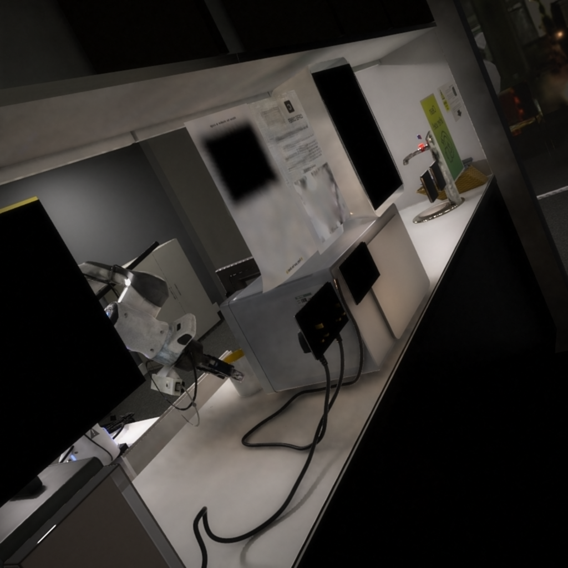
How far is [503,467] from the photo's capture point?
4.974 ft

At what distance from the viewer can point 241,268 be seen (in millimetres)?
1745

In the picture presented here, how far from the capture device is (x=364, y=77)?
2527mm

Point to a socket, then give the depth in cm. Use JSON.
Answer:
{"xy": [318, 309], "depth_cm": 97.6}

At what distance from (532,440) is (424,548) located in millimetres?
915

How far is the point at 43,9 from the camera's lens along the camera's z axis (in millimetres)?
1047

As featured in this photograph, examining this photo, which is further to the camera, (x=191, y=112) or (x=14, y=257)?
(x=191, y=112)

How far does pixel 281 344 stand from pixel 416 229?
1153 millimetres

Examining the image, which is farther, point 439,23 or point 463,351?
point 439,23

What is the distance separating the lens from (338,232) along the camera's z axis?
1.134 meters

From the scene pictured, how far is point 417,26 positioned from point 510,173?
0.756 meters

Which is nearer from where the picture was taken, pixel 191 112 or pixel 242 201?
pixel 242 201

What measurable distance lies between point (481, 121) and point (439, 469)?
1.685 meters

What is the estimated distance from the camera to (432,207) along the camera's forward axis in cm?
240.6

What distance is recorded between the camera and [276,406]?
127.0cm

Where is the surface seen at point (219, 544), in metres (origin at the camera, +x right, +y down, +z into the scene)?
(-0.100, 0.405, 0.884)

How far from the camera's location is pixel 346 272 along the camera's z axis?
3.608 ft

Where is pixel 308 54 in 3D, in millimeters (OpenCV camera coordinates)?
(55, -528, 1307)

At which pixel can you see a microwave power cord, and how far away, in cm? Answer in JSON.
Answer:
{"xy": [326, 406], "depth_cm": 98.3}
